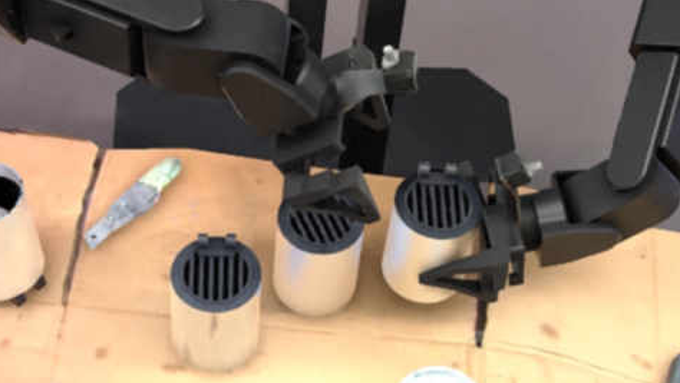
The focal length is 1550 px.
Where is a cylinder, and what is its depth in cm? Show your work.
Position in the image: (214, 281)
Endpoints: (215, 236), (215, 372)
Apparent span = 372 - 236 = 136 px
Real span ≈ 13.5 cm
Depth = focal length × real span / apparent span = 1550 × 13.5 / 136 = 153.9 cm
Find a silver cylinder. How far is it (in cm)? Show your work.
Position in the image: (428, 228)
Endpoints: (413, 300), (448, 163)
Apparent span = √((448 - 413)² + (300 - 163)²) = 141 px
Real span ≈ 14.4 cm
Depth = focal length × real span / apparent span = 1550 × 14.4 / 141 = 158.3 cm
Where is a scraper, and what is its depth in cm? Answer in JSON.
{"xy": [149, 184], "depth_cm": 160.0}
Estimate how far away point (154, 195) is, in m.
1.592
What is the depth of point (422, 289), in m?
1.504
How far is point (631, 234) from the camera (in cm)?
151.7
